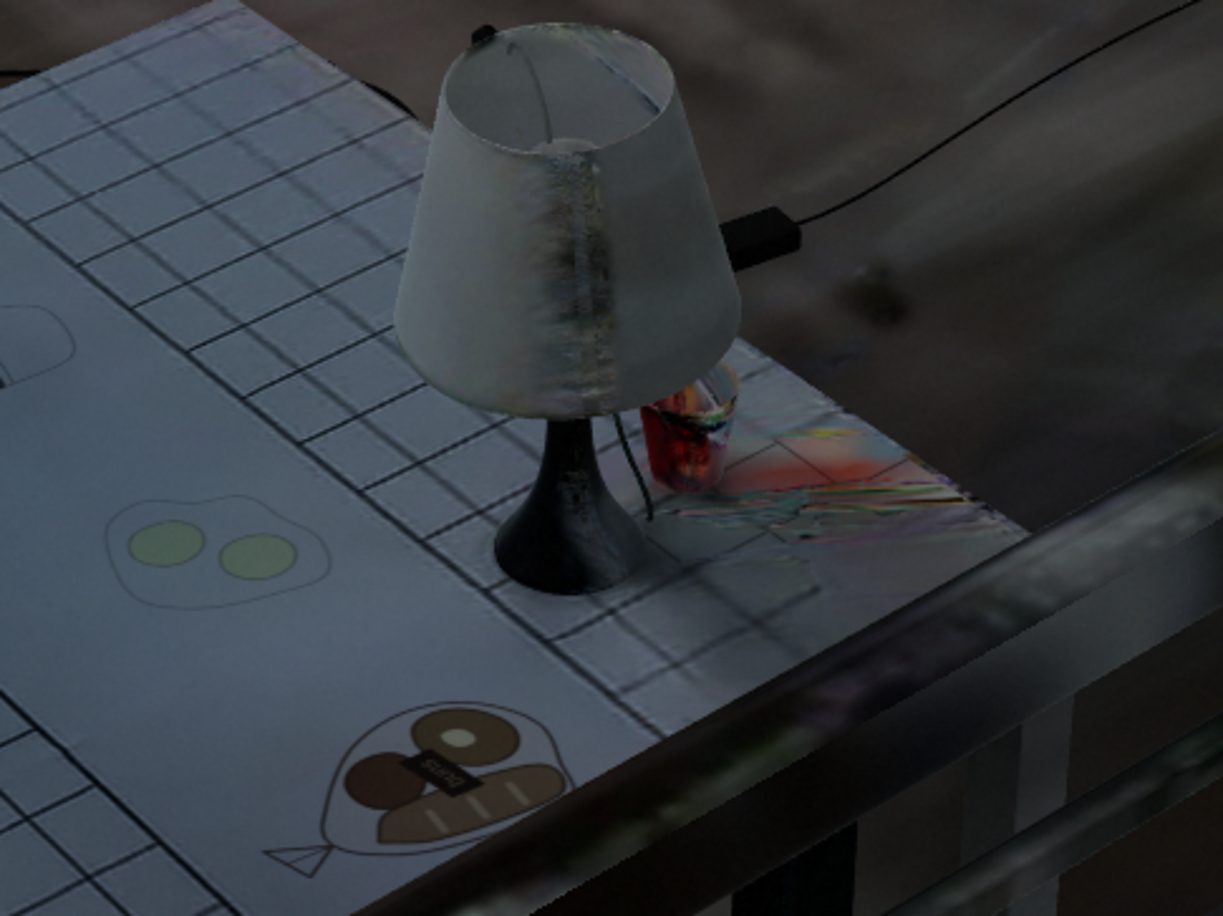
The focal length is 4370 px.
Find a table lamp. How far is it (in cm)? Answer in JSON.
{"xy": [583, 296], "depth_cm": 264.9}
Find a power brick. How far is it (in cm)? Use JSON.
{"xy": [775, 228], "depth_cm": 454.8}
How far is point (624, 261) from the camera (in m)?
2.646
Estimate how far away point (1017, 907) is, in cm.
298.6
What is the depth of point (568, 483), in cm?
284.0
